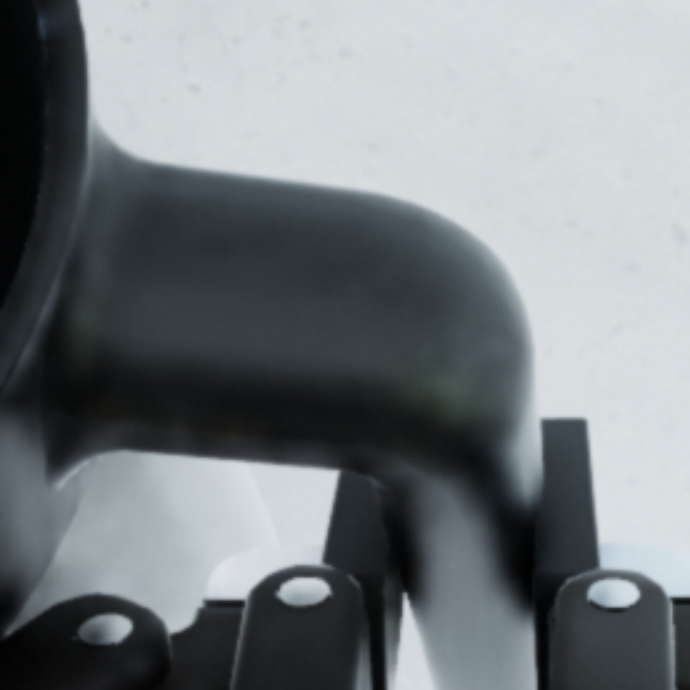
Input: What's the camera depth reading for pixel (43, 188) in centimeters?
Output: 15 cm
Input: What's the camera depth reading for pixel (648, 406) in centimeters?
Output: 39 cm
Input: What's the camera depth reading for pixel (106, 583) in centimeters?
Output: 18 cm
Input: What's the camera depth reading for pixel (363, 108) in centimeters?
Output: 43 cm
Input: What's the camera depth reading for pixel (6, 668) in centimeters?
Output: 16 cm
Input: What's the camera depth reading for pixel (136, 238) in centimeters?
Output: 15 cm
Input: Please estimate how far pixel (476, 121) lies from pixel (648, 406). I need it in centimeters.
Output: 9 cm
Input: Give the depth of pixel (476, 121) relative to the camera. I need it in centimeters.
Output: 43 cm
